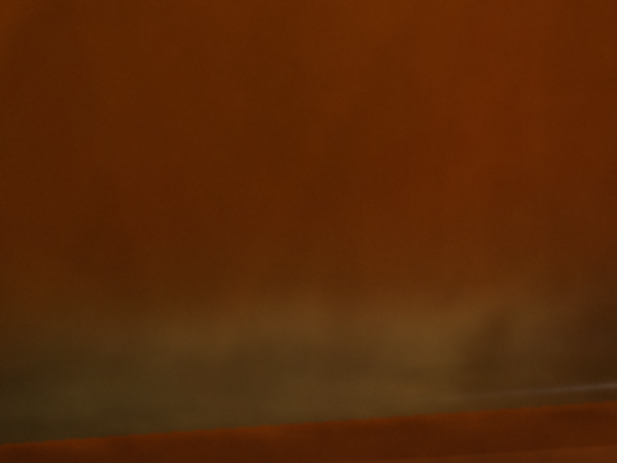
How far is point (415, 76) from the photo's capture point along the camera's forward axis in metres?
0.18

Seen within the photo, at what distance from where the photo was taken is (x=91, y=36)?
214 mm

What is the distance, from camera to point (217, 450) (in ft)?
0.61

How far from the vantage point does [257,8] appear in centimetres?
20.0

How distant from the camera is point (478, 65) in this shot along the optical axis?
179 mm

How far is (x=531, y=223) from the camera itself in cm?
16.7

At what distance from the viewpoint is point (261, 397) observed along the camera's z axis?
17.7 cm

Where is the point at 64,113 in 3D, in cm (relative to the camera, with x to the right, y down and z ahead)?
(-3.9, -1.9, 21.1)

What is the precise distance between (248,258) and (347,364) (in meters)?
0.02

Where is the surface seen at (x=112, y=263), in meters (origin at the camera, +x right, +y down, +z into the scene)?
(-0.029, 0.005, 0.196)

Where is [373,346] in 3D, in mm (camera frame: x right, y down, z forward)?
(9, 15, 172)

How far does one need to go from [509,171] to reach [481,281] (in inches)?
0.62

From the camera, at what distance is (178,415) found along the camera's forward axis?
18.3 centimetres

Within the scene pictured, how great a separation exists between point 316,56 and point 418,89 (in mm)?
19

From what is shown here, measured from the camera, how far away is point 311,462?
0.606 feet
